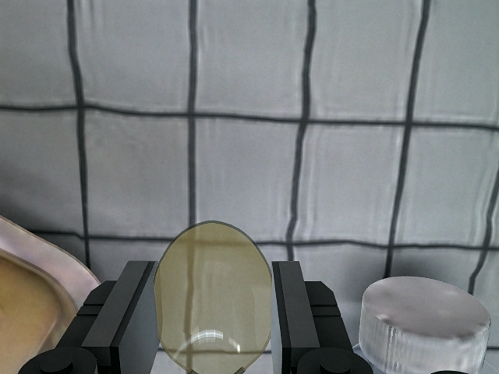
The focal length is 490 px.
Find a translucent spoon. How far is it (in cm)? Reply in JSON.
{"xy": [228, 292], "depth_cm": 12.4}
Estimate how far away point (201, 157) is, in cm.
17.3
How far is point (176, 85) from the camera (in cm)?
16.5
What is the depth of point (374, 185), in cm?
18.1
